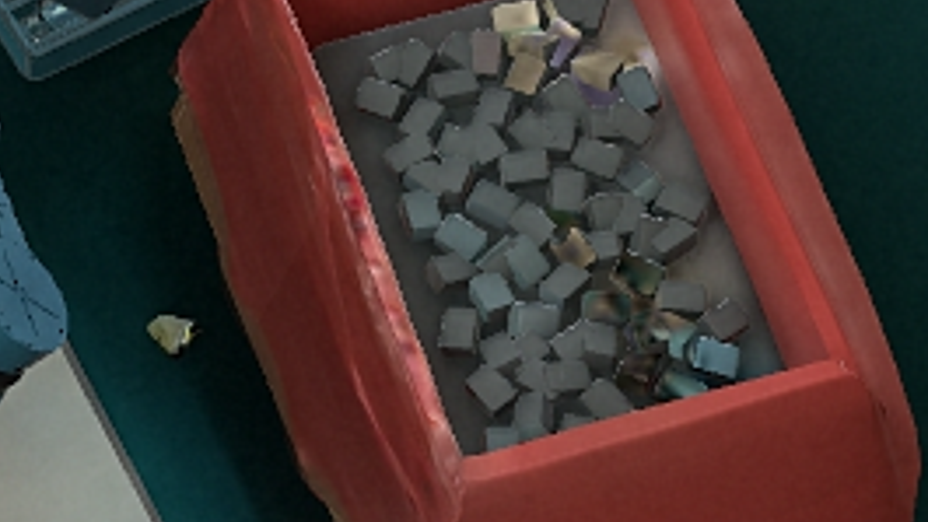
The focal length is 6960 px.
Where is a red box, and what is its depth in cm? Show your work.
Pixel: (442, 117)
Edge pixels: (263, 371), (812, 165)
Size in the image = √((812 − 263)² + (371 − 165)²) = 586 px
Real size ≈ 33.5 cm
Distance from the camera = focal length × real size / size in the image = 6960 × 33.5 / 586 = 397.9 cm
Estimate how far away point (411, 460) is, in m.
3.851
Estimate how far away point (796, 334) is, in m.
3.902
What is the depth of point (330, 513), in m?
3.960
